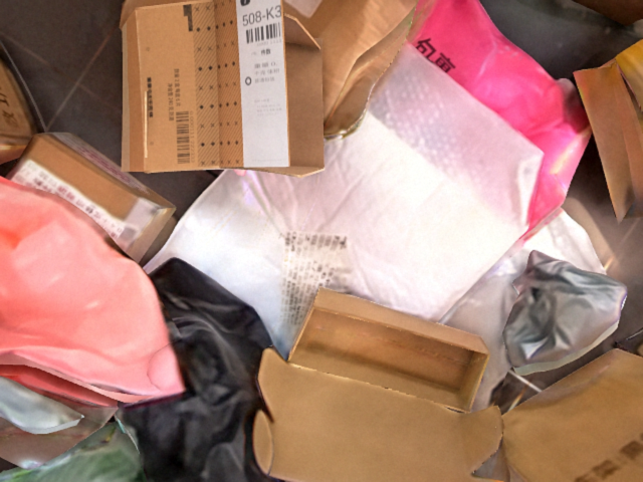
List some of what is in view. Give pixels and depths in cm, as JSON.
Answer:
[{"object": "grey plastic bag", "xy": [534, 339], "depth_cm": 53.7}, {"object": "brown cardboard box", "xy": [195, 91], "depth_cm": 41.0}, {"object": "open cardboard mailer box", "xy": [389, 386], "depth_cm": 52.6}]

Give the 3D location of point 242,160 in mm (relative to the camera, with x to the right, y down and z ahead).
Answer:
(-59, -61, 398)

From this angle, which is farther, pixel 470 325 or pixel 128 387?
pixel 470 325

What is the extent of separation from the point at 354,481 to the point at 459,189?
0.970 ft

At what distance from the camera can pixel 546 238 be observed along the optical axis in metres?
0.583

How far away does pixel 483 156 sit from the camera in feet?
1.774

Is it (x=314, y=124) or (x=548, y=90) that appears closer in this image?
(x=314, y=124)

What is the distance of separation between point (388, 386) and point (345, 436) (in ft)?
0.276

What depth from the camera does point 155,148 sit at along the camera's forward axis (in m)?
0.420

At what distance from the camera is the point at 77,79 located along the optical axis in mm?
563

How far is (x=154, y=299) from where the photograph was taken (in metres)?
0.425

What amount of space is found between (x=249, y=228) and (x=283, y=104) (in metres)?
0.214

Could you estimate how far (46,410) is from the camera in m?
0.351

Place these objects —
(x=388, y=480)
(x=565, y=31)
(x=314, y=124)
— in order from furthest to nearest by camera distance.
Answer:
(x=565, y=31), (x=314, y=124), (x=388, y=480)

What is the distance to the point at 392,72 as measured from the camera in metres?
0.555

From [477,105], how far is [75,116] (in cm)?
42.0

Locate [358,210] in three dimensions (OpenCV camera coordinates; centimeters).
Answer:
(3.8, -3.2, 55.2)

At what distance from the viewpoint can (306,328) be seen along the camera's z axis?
1.850ft
